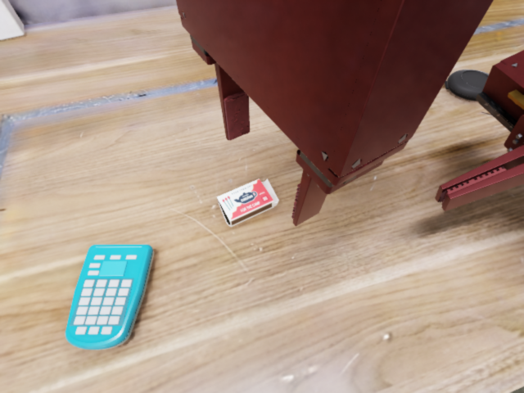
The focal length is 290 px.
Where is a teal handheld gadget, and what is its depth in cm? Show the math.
Pixel: (95, 295)
Opposite edges: (96, 349), (121, 243)
Size in the image = √((121 - 96)² + (349 - 243)²) = 109 px
Real size ≈ 9.1 cm
Depth = focal length · real size / size in the image = 290 · 9.1 / 109 = 24.2 cm
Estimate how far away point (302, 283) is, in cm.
28.4
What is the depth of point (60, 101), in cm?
43.7
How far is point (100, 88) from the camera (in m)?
0.454
